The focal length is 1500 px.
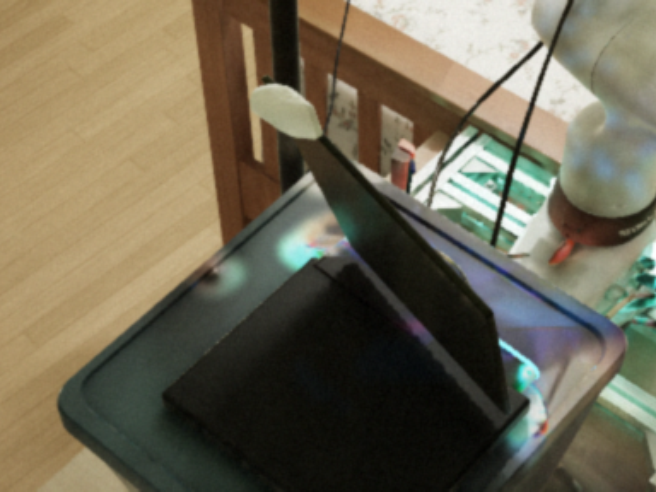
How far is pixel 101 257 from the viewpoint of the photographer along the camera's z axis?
116.36 inches

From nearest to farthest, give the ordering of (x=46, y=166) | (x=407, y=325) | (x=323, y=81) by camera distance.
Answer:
(x=407, y=325)
(x=323, y=81)
(x=46, y=166)

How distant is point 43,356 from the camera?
110.51 inches

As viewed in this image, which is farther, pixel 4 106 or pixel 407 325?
pixel 4 106

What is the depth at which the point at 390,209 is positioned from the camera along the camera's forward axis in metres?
1.290

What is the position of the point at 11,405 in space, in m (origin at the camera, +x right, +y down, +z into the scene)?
(-0.580, 0.292, 2.738)

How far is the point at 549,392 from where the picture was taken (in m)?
1.459

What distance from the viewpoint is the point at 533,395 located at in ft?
4.781

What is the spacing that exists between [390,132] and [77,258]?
1015 mm

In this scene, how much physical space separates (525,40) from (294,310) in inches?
32.94

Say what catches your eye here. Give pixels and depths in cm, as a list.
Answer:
- laptop [400, 385]: 143.7 cm

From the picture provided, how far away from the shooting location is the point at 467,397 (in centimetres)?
142.7

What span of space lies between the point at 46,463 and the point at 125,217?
0.578m

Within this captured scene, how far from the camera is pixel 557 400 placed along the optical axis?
4.767 ft

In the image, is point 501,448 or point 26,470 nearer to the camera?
point 501,448

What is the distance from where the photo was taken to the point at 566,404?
1.446 metres

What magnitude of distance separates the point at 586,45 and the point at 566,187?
0.684 ft

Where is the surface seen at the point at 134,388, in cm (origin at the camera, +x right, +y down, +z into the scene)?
(-19.0, 14.0, 147.0)
